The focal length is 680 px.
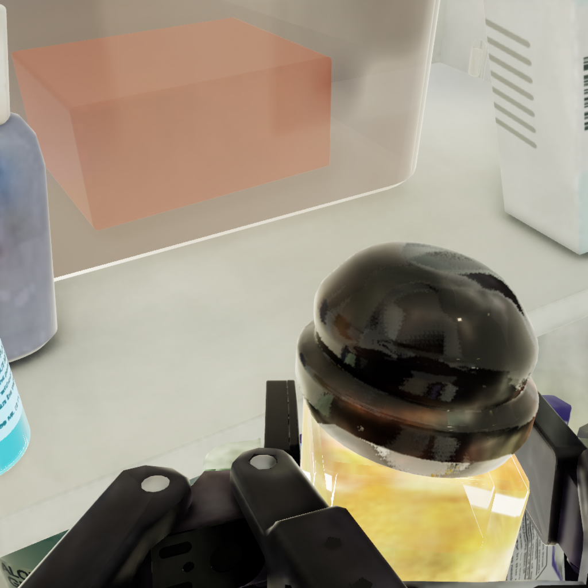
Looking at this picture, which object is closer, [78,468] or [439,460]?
[439,460]

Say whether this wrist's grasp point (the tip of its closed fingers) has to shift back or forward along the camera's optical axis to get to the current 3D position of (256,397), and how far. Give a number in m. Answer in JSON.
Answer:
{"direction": "forward", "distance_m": 0.050}

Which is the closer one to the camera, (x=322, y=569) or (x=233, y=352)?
(x=322, y=569)

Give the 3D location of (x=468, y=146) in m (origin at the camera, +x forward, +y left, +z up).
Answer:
(0.388, -0.100, 0.085)

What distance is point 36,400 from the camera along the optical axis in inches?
8.71

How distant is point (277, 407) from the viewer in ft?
0.488

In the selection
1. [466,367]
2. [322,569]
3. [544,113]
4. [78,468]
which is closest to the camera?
[322,569]

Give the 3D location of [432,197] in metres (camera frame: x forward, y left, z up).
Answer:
(0.336, -0.069, 0.048)

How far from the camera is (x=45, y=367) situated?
0.770 ft

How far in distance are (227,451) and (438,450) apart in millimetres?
43

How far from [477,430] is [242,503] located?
42 mm

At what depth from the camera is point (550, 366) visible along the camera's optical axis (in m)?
0.510

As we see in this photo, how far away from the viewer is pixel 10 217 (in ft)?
0.680

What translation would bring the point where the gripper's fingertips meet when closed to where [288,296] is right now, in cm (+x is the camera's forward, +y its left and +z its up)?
(9.7, 2.7, 2.8)

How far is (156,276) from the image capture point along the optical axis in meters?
0.281

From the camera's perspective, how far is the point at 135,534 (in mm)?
102

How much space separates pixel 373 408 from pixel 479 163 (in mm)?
282

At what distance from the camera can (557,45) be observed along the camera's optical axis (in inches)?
9.33

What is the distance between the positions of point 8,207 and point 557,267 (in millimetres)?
211

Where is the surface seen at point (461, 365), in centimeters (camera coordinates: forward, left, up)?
(11.0, -2.7, -1.2)

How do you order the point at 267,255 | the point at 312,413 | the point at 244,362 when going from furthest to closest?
the point at 267,255, the point at 244,362, the point at 312,413

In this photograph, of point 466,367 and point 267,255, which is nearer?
point 466,367

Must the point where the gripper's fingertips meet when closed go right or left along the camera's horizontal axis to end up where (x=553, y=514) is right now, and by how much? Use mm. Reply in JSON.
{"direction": "right", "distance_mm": 26}

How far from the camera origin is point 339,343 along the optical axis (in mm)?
117

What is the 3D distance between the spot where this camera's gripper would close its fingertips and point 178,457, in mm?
71

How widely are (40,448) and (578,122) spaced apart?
0.708 feet

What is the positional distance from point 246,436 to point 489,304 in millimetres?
120
